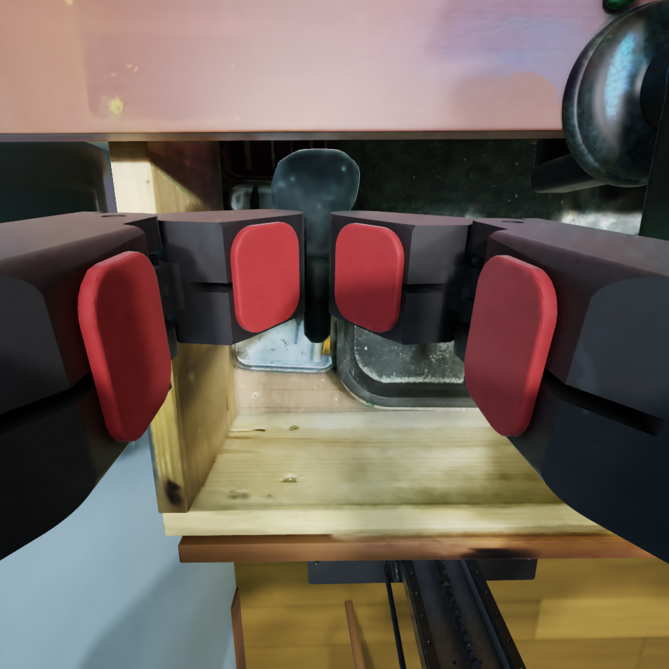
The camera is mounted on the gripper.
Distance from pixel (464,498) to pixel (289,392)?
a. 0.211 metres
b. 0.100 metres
a
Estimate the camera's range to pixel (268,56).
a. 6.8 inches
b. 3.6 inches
a
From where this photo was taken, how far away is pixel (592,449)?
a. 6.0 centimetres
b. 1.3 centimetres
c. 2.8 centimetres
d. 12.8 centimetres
a
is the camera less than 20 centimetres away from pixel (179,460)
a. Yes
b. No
b
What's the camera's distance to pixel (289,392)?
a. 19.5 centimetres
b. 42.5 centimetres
b
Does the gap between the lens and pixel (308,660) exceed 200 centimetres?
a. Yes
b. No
b
